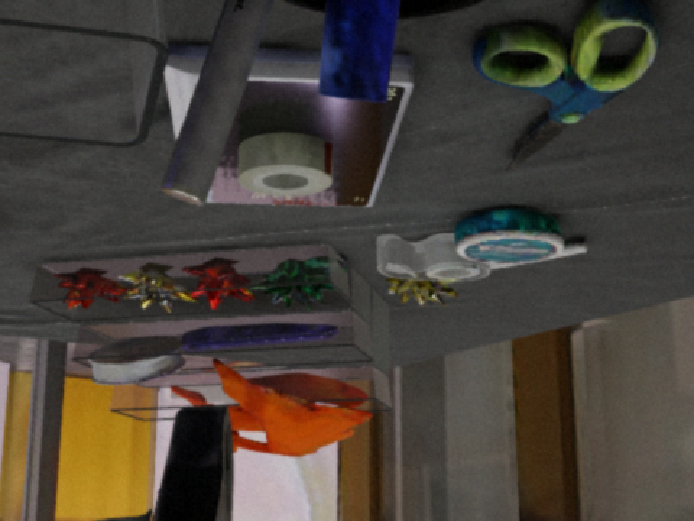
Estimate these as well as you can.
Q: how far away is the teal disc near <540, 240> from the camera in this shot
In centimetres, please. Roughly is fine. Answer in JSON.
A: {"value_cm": 78}
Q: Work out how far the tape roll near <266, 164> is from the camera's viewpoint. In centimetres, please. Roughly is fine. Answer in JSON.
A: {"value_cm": 59}
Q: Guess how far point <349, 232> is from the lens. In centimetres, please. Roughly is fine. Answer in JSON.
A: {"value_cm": 84}
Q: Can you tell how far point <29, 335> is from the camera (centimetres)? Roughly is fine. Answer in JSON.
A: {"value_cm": 121}
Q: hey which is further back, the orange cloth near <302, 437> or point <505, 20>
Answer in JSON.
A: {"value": "orange cloth near <302, 437>"}
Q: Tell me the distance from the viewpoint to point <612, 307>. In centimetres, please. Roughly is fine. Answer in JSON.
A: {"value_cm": 108}
